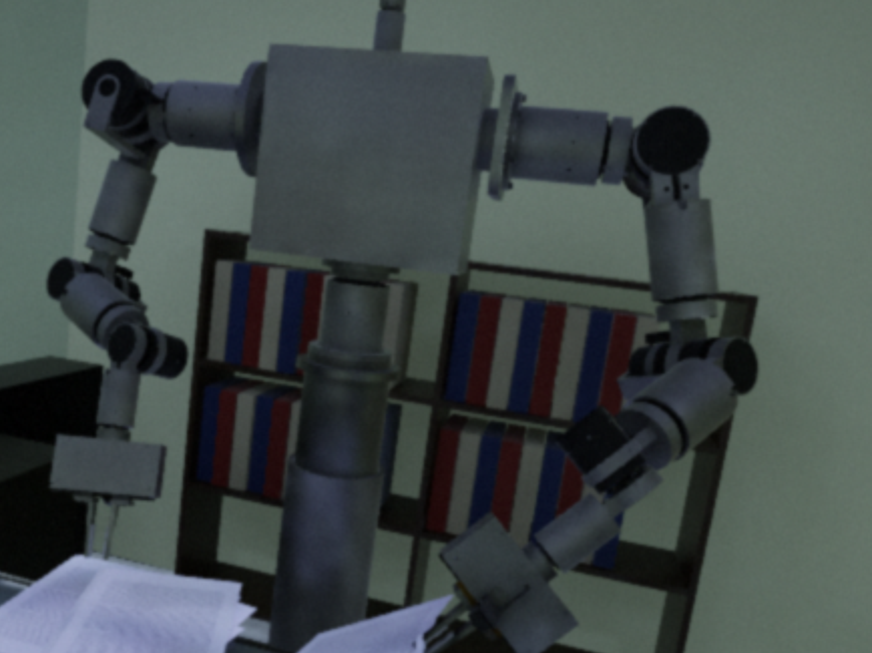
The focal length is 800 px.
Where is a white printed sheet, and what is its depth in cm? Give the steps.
Position in the image: (151, 645)
Edges: (72, 619), (227, 637)
Size in pixels = √((227 − 72)² + (637 − 619)²) = 156 px
Real size ≈ 20.7 cm
Distance = focal length × real size / size in pixels = 800 × 20.7 / 156 = 106.2 cm
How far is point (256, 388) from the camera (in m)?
2.61
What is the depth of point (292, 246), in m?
1.20
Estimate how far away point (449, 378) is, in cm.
232.0
